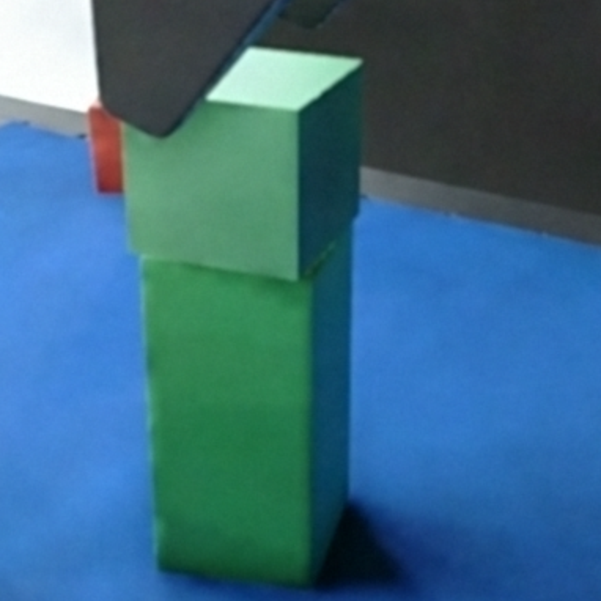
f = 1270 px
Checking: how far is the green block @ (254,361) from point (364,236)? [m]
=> About 0.151 m, straight-line.
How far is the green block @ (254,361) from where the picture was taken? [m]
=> Its depth is about 0.204 m.
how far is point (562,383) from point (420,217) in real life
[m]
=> I get 0.097 m.
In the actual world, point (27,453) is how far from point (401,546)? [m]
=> Estimated: 0.081 m.
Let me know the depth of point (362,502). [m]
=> It's roughly 0.241 m from the lens.
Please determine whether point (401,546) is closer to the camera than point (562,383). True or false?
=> true
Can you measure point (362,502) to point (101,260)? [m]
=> Around 0.132 m, point to point.
